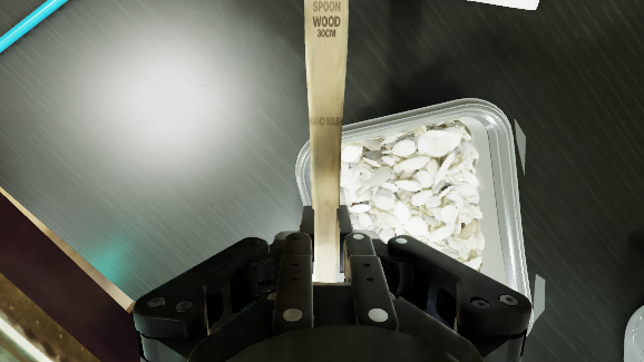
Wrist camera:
The side-to-side move that centers the gripper on the blue rod is 207 mm to the left.
The camera's distance to the blue rod comes out to 270 mm.
The vertical component of the blue rod's offset from the gripper axis, in the wrist image, is 120 mm up.
